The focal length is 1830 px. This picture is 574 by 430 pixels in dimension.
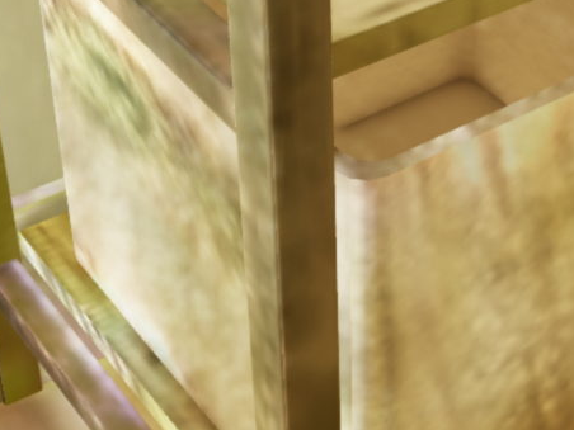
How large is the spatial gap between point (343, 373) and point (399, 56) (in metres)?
0.358

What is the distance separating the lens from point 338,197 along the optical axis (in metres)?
0.670

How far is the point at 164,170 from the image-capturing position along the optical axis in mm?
816

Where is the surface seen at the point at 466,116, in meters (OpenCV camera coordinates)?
(0.104, -0.057, 1.055)

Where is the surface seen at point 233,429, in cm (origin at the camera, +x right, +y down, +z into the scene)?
(-2.5, 10.1, 86.3)

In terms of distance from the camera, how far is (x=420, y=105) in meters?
1.064

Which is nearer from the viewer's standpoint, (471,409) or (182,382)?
(471,409)

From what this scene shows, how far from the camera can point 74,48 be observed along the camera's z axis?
86.0cm

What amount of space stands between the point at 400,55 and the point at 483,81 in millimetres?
59

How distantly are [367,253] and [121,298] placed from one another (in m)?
0.284

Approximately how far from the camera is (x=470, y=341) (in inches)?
29.33

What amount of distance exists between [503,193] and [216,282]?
6.32 inches

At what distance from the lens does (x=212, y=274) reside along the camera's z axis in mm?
811

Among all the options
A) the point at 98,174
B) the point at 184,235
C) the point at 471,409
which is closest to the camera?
the point at 471,409

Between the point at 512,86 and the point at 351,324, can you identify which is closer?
the point at 351,324

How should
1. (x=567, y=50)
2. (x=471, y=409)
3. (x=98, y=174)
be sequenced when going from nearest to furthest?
(x=471, y=409)
(x=98, y=174)
(x=567, y=50)

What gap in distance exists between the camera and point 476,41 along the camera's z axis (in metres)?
1.063

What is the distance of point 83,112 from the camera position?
0.883m

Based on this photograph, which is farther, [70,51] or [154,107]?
[70,51]

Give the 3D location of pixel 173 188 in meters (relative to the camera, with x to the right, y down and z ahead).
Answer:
(-0.051, -0.012, 0.814)

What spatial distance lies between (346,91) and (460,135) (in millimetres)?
364

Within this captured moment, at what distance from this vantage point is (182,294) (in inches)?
33.69

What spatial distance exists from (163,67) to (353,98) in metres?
0.287
